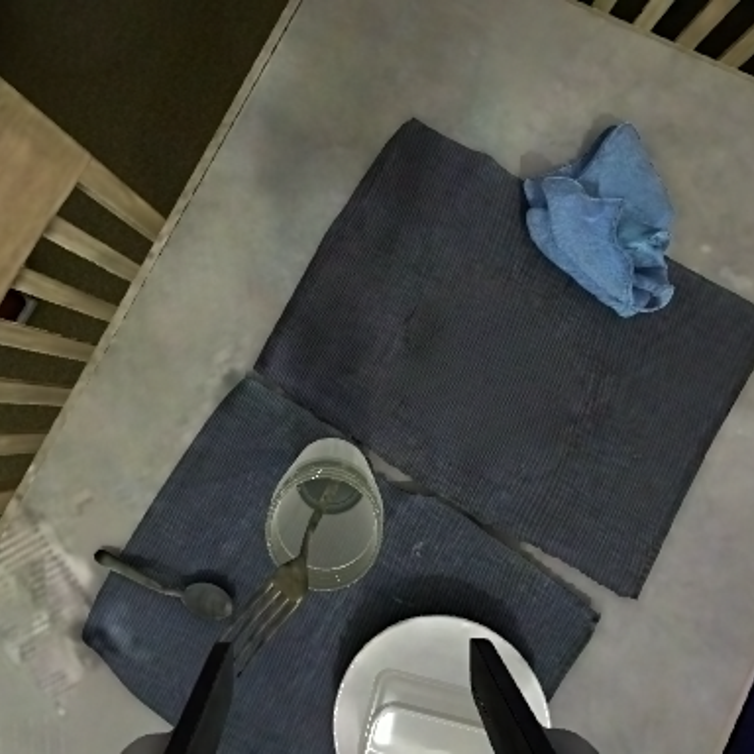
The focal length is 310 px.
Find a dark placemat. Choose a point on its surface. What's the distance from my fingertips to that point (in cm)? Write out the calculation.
Where the fingertips would meet: at (350, 634), depth ≈ 12.6 cm
Dark placemat: at (487, 350), depth ≈ 32.4 cm
Ahead = object depth - fingertip depth = 32.4 - 12.6 = 19.8 cm
Right of the fingertips ≈ 15.4 cm
Down from the fingertips ≈ -13.4 cm
Distance = sqrt(ahead^2 + right^2 + down^2) = sqrt(19.8^2 + 15.4^2 + (-13.4)^2) = 28.4 cm
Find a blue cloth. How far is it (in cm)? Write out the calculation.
Pixel: (599, 213)
Edge pixels: (548, 259), (669, 200)
Span in pixels = sqrt((669 - 548)^2 + (259 - 200)^2) = 135 px
Physical span ≈ 12.8 cm
Depth = focal length * physical span / span in pixels = 310 * 12.8 / 135 = 29.4 cm
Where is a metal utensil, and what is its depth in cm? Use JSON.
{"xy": [207, 603], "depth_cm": 30.9}
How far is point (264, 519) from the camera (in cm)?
31.8
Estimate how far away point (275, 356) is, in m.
0.328
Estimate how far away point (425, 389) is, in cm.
32.2
